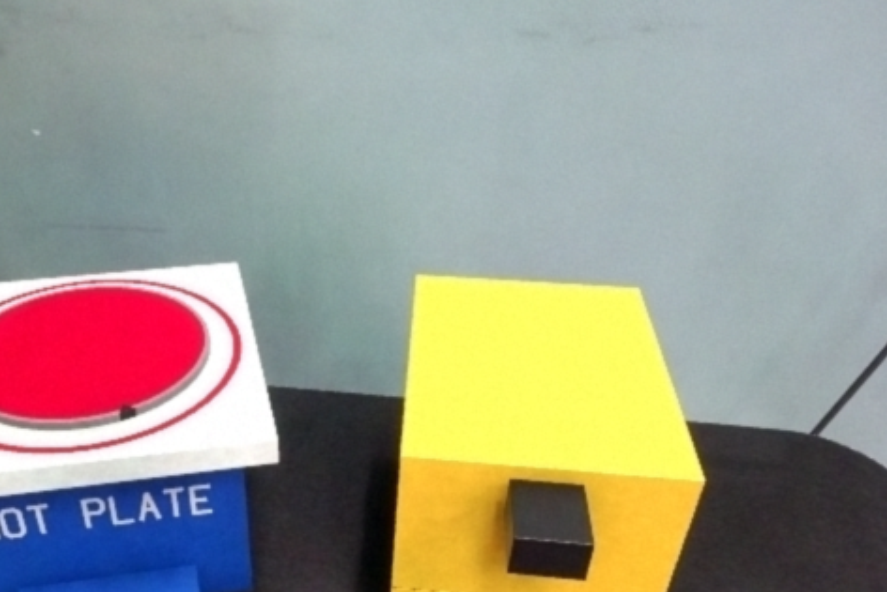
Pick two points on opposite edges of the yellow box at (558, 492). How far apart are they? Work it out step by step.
True size ≈ 9.6 cm
Endpoints: (398, 482), (696, 502)
Apparent size = √((696 − 398)² + (502 − 482)²) = 299 px
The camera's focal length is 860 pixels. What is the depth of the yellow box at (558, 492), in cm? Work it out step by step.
Depth = focal length × true size ÷ apparent size = 860 × 9.6 ÷ 299 = 27.6 cm
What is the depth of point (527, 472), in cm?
27.7
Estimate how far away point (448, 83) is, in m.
0.686
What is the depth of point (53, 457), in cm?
32.0
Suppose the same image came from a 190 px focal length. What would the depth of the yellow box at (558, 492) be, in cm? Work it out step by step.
Depth = focal length × true size ÷ apparent size = 190 × 9.6 ÷ 299 = 6.1 cm
